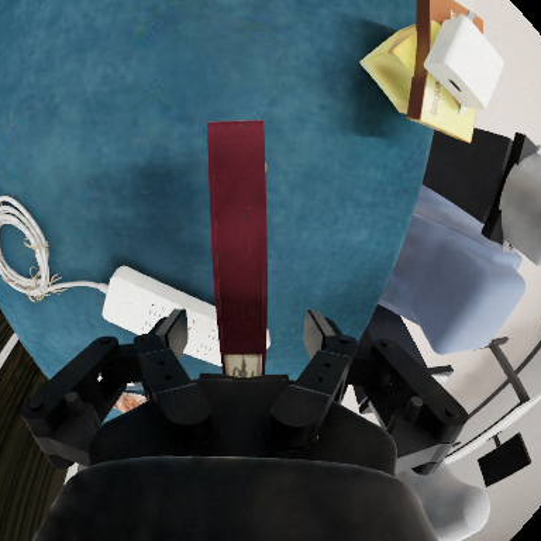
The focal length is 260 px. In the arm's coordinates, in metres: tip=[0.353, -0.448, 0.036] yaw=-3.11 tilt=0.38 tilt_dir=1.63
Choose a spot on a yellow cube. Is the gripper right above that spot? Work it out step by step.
Yellow cube: at (399, 48)
Going straight down, the gripper lands at: (246, 311)
Error right in the image ≈ 0.115 m
Error up in the image ≈ 0.179 m
Image right, in the arm's axes = (cos(yaw), sin(yaw)) = (cos(-3.11), sin(-3.11)) = (-1.000, -0.032)
Image up, in the arm's axes = (-sin(yaw), cos(yaw)) = (0.032, -1.000)
Move = error right * image right + error up * image up = 0.115 * (-1.000, -0.032) + 0.179 * (0.032, -1.000) = (-0.109, -0.183) m
Goal = tip + move = (0.353, -0.448) + (-0.109, -0.183) = (0.244, -0.631) m
Distance to move = sqrt((-0.109)^2 + (-0.183)^2) = 0.213 m
Lined up (within 0.02 m)? 0.213 >= 0.02, so no
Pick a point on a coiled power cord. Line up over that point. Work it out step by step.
Coiled power cord: at (41, 257)
Going straight down, the gripper lands at: (246, 311)
Error right in the image ≈ -0.282 m
Error up in the image ≈ -0.034 m (measured in the arm's xy plane; from this camera angle, the point appears above the landing spot)
Image right, in the arm's axes = (cos(yaw), sin(yaw)) = (cos(-3.11), sin(-3.11)) = (-1.000, -0.032)
Image up, in the arm's axes = (-sin(yaw), cos(yaw)) = (0.032, -1.000)
Move = error right * image right + error up * image up = -0.282 * (-1.000, -0.032) + (-0.034) * (0.032, -1.000) = (0.281, 0.043) m
Goal = tip + move = (0.353, -0.448) + (0.281, 0.043) = (0.634, -0.405) m
Distance to move = sqrt(0.281^2 + 0.043^2) = 0.284 m
Lined up before the move (within 0.02 m)? 0.284 >= 0.02, so no
